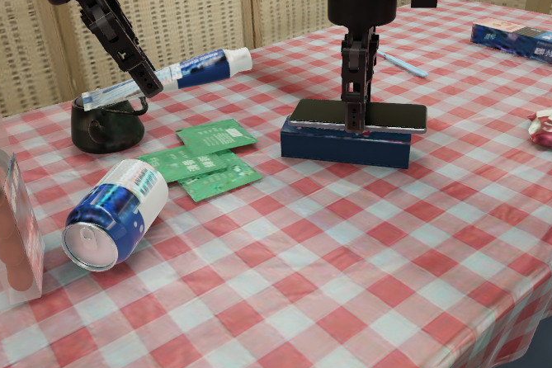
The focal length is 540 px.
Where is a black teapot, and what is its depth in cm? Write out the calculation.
Position in the image: (115, 136)
Endpoints: (71, 124), (143, 125)
Size in the image = √((143 - 71)² + (125 - 124)²) = 72 px
Actual size ≈ 9.3 cm
Depth = focal length × actual size / size in the image = 540 × 9.3 / 72 = 69.8 cm
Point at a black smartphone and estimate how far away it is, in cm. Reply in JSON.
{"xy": [379, 118], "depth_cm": 63.2}
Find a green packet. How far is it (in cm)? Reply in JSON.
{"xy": [165, 160], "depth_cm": 67.4}
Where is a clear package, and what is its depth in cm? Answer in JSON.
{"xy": [11, 257], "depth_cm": 44.6}
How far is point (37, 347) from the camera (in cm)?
42.8
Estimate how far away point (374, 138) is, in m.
0.638
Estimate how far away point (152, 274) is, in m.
0.500
